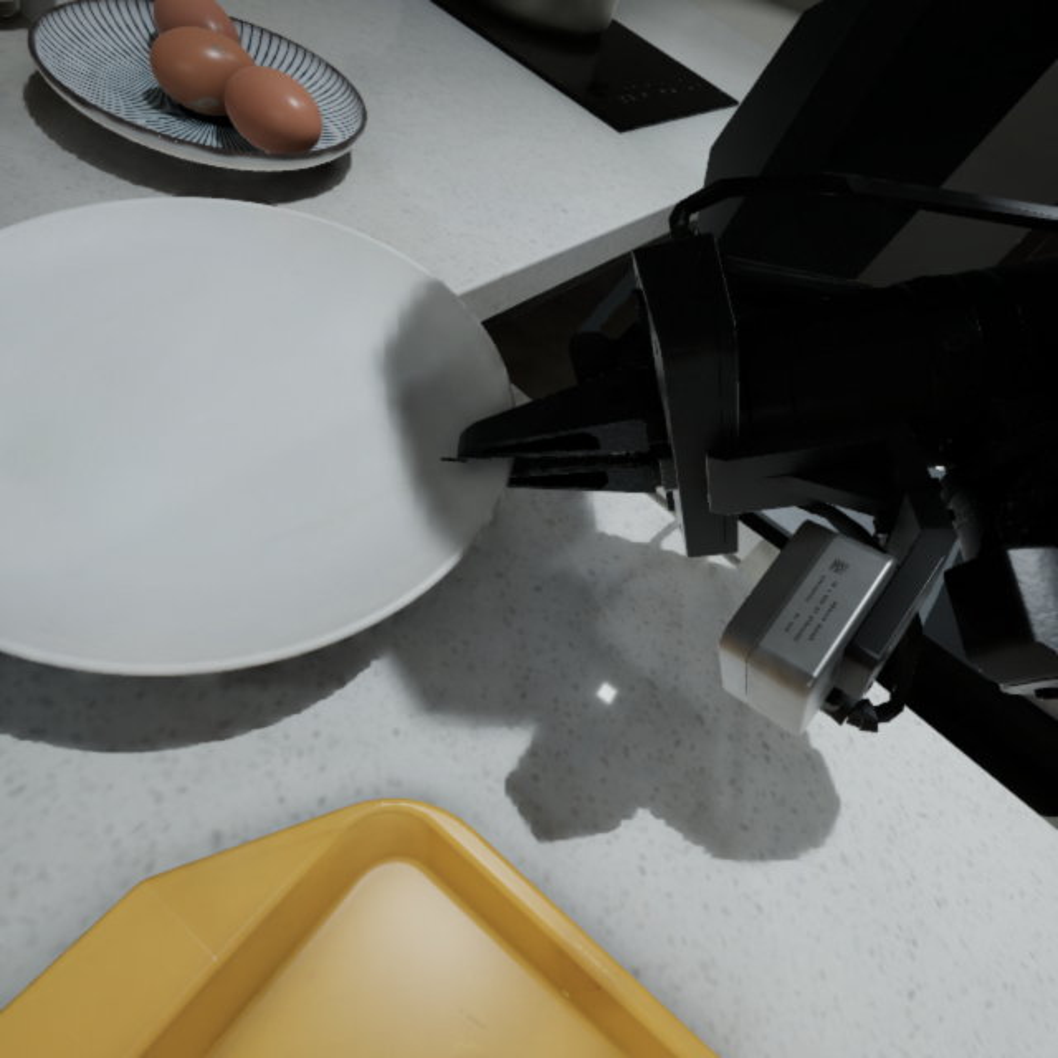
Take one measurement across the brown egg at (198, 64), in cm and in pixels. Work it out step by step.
Actual size ≈ 4.4 cm
Edge pixels: (177, 102), (216, 33)
Size in the image = √((216 - 177)² + (102 - 33)²) = 79 px
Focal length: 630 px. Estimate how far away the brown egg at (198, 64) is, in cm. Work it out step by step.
Distance = focal length · actual size / size in the image = 630 · 4.4 / 79 = 35.1 cm
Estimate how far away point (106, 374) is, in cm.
21.7
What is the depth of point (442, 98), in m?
0.541
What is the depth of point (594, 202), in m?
0.518
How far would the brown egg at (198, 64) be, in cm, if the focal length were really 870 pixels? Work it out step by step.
Distance = focal length · actual size / size in the image = 870 · 4.4 / 79 = 48.5 cm
